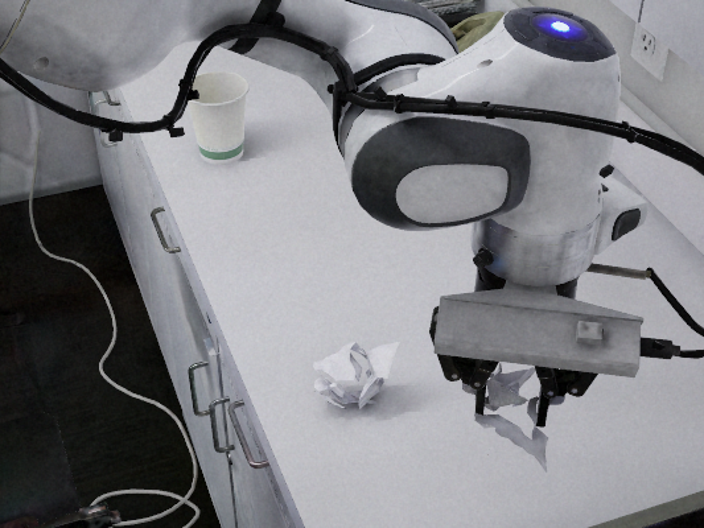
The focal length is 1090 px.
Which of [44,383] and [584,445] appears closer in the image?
[584,445]

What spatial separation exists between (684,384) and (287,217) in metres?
0.539

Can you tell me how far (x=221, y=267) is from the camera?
1.337 metres

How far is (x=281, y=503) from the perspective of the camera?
129.3 cm

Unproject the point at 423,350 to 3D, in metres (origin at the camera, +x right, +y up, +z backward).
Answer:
(0.080, -0.097, -1.225)

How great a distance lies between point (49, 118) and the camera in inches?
102.25

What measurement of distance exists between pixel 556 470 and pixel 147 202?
1.043 metres

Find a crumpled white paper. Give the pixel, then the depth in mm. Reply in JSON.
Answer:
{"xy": [505, 395], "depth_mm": 889}

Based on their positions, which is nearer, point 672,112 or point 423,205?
point 423,205

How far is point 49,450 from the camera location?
1213 millimetres

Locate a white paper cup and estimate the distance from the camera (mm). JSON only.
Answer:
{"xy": [225, 128], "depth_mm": 1464}

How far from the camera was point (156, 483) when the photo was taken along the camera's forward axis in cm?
214.9

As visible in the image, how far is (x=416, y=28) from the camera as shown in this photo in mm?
728

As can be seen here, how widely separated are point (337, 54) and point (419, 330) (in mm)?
593

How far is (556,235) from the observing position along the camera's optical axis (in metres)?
0.716

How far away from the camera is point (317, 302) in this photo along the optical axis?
4.221 feet

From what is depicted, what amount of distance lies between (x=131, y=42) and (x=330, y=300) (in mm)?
738

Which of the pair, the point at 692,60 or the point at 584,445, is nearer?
the point at 692,60

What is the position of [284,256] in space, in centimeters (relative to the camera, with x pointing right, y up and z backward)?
(-8.4, 0.9, -135.3)
